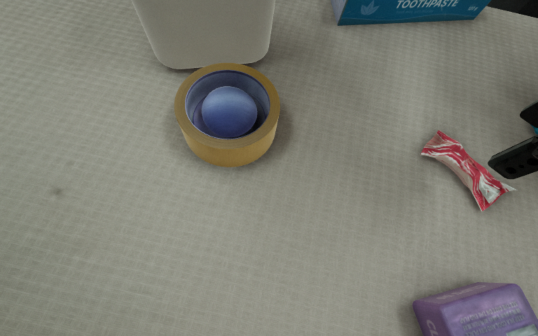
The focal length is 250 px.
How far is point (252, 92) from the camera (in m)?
0.265
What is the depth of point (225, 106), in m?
0.225
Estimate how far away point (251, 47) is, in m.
0.274
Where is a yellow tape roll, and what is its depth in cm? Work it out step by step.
Pixel: (270, 96)
Endpoints: (227, 63), (227, 167)
Size in pixels = 167 - 63 = 104 px
Physical size ≈ 10.2 cm
Depth = focal length * physical size / size in pixels = 250 * 10.2 / 104 = 24.5 cm
